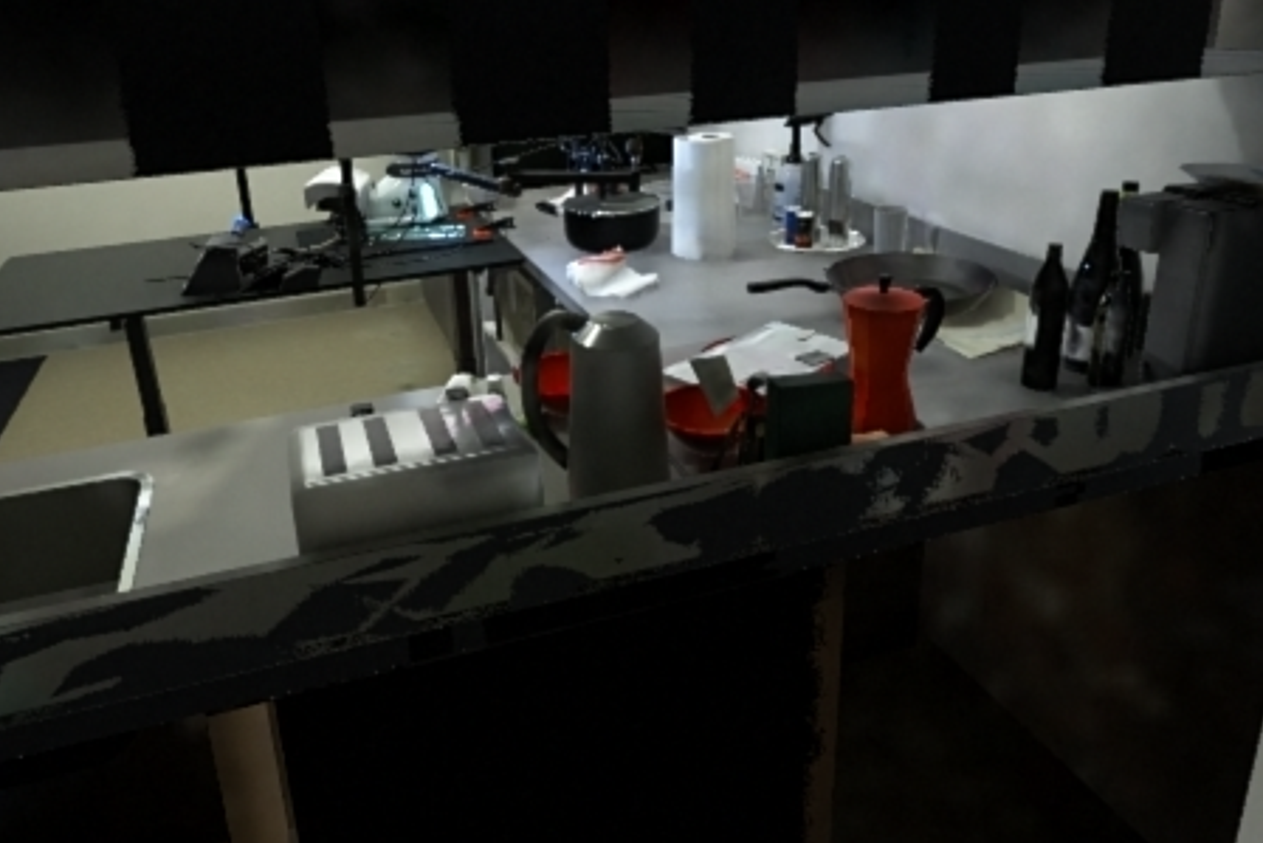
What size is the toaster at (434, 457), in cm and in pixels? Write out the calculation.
Actual size ~ 25.1 cm
Opposite edges: (290, 487), (529, 439)
Size in the image = sqrt((529 - 290)**2 + (487 - 439)**2) = 244 px
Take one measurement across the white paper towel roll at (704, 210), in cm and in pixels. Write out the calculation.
Actual size ~ 29.8 cm
Opposite edges: (704, 133), (704, 262)
Size in the image = 262 - 133 = 129 px
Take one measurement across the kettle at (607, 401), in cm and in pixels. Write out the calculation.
Actual size ~ 18.6 cm
Opposite edges: (521, 409), (664, 397)
Size in the image = sqrt((664 - 521)**2 + (409 - 397)**2) = 144 px
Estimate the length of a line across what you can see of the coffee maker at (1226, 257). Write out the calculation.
Actual size ~ 23.7 cm
Opposite edges: (1216, 189), (1243, 363)
Size in the image = sqrt((1243 - 1216)**2 + (363 - 189)**2) = 176 px
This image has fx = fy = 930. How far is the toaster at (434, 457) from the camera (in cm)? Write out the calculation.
Distance = focal length * actual size / size in the image = 930 * 25.1 / 244 = 95.7 cm
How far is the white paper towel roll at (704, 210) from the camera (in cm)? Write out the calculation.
Distance = focal length * actual size / size in the image = 930 * 29.8 / 129 = 214.8 cm
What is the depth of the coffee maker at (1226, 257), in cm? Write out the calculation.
Distance = focal length * actual size / size in the image = 930 * 23.7 / 176 = 125.2 cm
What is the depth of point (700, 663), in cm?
109.3
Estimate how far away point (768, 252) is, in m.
2.23
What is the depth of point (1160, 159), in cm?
150.1
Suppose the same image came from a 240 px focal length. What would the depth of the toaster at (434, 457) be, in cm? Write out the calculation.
Distance = focal length * actual size / size in the image = 240 * 25.1 / 244 = 24.7 cm
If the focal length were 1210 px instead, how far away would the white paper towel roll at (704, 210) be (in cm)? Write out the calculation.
Distance = focal length * actual size / size in the image = 1210 * 29.8 / 129 = 279.5 cm
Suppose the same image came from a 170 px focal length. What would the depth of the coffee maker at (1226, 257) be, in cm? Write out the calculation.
Distance = focal length * actual size / size in the image = 170 * 23.7 / 176 = 22.9 cm
